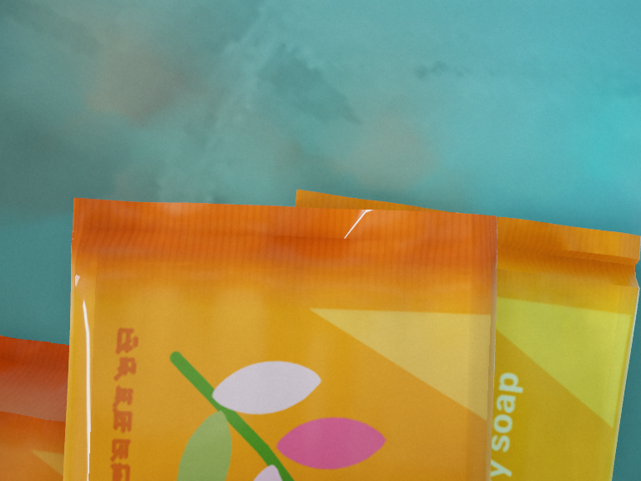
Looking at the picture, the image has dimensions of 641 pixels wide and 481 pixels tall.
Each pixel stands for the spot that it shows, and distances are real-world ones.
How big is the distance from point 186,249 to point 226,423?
0.088 ft

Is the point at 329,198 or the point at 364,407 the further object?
the point at 329,198

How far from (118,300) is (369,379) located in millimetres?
38

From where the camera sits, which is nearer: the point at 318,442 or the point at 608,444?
the point at 318,442

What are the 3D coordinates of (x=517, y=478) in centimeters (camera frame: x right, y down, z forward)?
(3.5, 4.2, 15.9)

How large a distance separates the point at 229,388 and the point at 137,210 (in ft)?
0.108

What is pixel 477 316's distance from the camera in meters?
0.131

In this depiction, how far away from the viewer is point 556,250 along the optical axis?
0.169 metres

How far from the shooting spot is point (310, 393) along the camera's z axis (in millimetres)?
131

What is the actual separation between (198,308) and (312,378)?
0.019m

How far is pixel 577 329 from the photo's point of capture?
16.0 centimetres

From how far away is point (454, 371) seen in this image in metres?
0.130

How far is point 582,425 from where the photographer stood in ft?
0.522

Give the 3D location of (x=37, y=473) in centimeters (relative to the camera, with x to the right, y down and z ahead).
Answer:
(-4.9, 4.1, 15.9)

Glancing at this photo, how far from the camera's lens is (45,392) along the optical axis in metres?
0.174

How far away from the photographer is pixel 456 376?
130mm

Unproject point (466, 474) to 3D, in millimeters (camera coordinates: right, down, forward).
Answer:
(21, 34, 130)

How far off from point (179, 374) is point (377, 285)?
0.103 ft

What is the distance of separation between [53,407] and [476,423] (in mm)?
81

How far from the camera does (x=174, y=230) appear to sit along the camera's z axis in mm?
141

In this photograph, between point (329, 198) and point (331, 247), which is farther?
point (329, 198)
